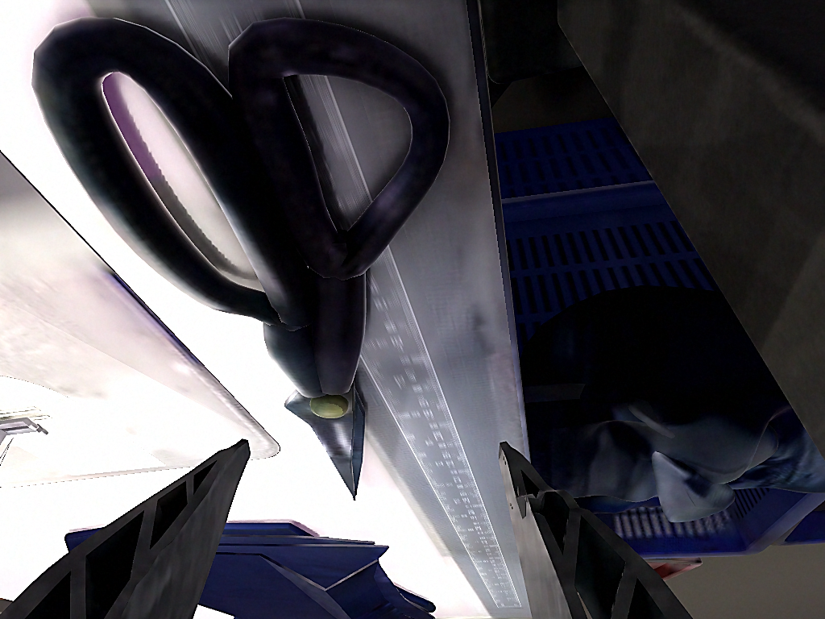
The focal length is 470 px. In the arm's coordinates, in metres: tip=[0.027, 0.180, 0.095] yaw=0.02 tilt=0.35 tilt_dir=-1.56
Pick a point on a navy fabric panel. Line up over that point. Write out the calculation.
Navy fabric panel: at (273, 541)
Spot straight below the gripper: (384, 285)
Gap right in the image ~ -0.083 m
Gap up in the image ~ -0.226 m
Image right, in the arm's axes = (cos(yaw), sin(yaw)) = (cos(0.02), sin(0.02)) = (1.000, 0.020)
Image up, in the arm's axes = (-sin(yaw), cos(yaw)) = (-0.020, 1.000)
Move = gap right * image right + gap up * image up = -0.083 * (1.000, 0.020) + (-0.226) * (-0.020, 1.000) = (-0.078, -0.228) m
Goal = tip + move = (0.027, 0.180) + (-0.078, -0.228) = (-0.051, -0.048) m
Distance to move = sqrt((-0.078)**2 + (-0.228)**2) = 0.241 m
Lined up before the move (within 0.02 m)? 0.241 >= 0.02, so no
